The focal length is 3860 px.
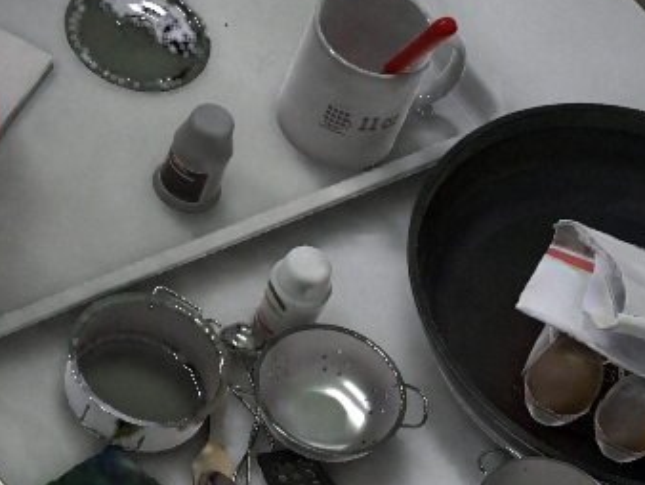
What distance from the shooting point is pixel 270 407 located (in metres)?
2.39

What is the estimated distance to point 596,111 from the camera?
2557mm

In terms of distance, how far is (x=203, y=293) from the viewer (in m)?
2.45

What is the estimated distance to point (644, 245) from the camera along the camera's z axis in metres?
2.57

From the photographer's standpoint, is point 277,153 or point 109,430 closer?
point 109,430

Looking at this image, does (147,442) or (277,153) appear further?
(277,153)

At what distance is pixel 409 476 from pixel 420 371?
84 mm

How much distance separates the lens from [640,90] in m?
2.66

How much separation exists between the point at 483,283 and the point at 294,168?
0.14 meters

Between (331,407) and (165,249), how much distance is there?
15.2cm

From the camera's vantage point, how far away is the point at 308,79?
8.185 feet

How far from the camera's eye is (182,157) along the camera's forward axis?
2447 mm

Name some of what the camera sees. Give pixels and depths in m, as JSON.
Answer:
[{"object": "white mug", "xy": [355, 102], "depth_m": 2.483}, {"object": "steel pot", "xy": [136, 354], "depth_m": 2.402}, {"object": "grey shaker bottle", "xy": [201, 186], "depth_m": 2.462}]

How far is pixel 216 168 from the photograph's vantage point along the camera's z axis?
245.1 centimetres

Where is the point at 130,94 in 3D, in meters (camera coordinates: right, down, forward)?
(-0.126, -0.097, 2.526)

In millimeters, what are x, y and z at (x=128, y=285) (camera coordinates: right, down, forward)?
(-121, 27, 2401)

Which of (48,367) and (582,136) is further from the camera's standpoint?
(582,136)

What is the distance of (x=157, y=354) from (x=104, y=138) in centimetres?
16.9
